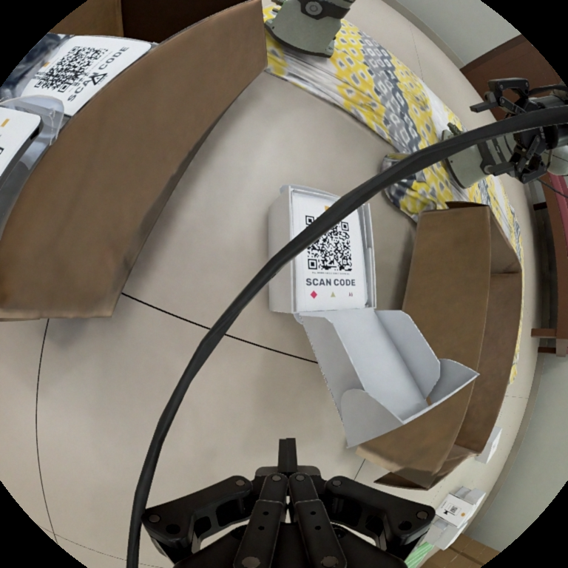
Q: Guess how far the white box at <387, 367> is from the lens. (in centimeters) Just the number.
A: 22.7
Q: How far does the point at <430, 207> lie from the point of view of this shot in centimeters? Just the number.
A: 44.0
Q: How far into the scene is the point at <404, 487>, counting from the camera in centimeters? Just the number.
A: 25.0
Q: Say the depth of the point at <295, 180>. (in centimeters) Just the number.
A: 35.0
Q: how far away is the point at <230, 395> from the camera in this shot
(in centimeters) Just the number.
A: 29.2
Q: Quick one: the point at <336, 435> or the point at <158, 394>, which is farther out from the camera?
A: point at <336, 435>
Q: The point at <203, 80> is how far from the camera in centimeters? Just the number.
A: 18.4
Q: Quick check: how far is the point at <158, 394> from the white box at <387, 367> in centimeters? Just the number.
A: 28.0
